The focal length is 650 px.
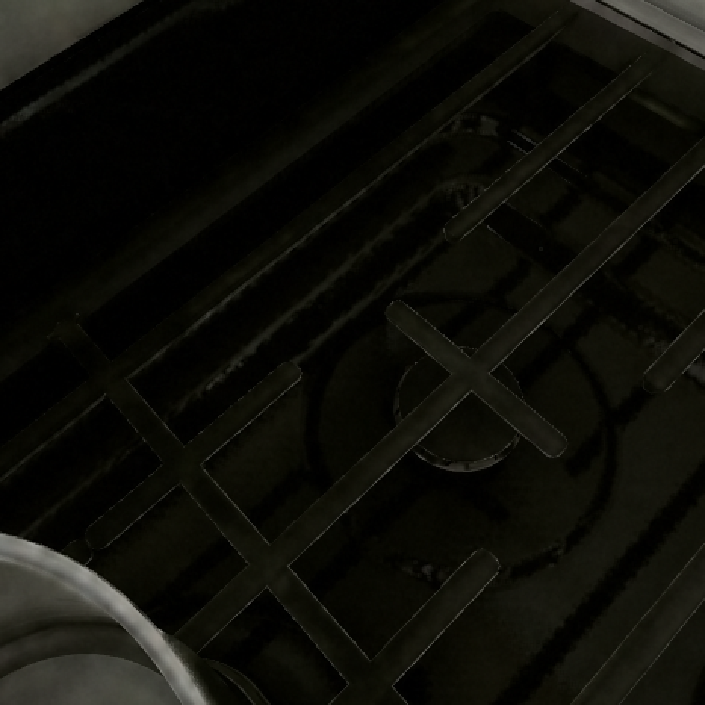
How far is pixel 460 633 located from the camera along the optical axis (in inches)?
10.54

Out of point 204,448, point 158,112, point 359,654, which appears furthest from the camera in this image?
point 158,112

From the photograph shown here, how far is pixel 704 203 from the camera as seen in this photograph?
32.6 centimetres

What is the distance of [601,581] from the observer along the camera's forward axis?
27.6 centimetres

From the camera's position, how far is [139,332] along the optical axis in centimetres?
30.3

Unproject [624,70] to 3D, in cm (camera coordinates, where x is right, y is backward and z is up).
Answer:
(13.2, -32.5, 13.8)

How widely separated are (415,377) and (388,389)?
28 millimetres

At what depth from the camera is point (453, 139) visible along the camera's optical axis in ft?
1.190

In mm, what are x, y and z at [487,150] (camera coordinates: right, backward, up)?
(73, -359, 110)

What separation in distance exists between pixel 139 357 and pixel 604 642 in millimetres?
221

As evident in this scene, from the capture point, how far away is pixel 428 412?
0.803 feet

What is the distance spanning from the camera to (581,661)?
10.31 inches

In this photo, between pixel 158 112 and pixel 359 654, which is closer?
pixel 359 654

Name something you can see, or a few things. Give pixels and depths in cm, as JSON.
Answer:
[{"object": "gas stove", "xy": [554, 18], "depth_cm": 33.9}]

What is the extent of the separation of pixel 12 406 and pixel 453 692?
22.7cm

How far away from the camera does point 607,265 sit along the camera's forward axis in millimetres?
325

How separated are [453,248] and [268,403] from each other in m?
0.156

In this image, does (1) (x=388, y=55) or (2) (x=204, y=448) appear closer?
(2) (x=204, y=448)
